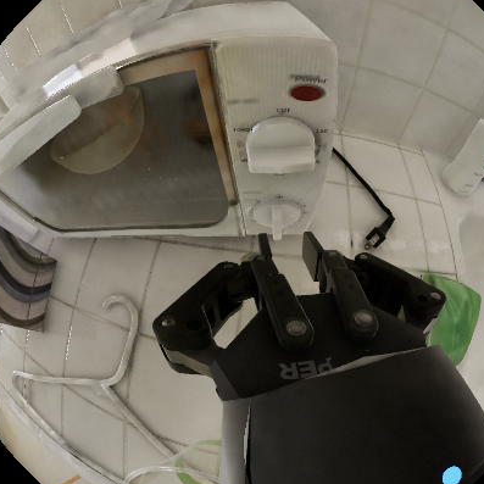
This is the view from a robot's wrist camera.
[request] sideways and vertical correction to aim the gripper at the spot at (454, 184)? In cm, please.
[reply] right: 30.9, up: 5.1
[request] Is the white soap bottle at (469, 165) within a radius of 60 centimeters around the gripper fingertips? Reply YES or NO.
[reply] YES
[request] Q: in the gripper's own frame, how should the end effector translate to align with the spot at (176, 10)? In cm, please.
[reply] left: 9.9, up: 23.0
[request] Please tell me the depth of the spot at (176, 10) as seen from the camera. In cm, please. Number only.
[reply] 12.5
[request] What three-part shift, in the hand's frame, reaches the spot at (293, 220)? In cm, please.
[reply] right: 1.1, up: 1.1, forward: 2.5
